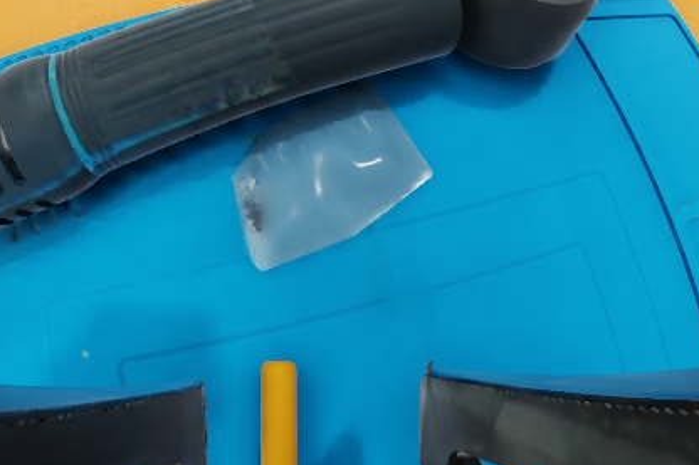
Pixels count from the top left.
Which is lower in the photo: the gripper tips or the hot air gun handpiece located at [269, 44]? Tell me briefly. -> The gripper tips are lower in the photo.
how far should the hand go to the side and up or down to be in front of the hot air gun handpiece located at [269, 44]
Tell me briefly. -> Shift it 0.4 inches to the left and 2.7 inches up.
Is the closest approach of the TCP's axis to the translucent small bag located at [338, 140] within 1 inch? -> No
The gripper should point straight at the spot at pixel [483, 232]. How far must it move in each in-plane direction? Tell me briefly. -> Translate 1.8 inches to the right and 1.0 inches up.
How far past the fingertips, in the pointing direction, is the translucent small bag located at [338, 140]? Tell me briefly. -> Around 2.1 inches forward.
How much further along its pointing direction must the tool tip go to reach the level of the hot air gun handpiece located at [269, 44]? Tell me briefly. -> The hot air gun handpiece located at [269, 44] is 1.3 inches ahead.
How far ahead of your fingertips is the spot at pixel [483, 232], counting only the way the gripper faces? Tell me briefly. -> 1.9 inches forward.
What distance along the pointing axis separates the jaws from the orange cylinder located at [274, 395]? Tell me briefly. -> Estimated 0.9 inches.
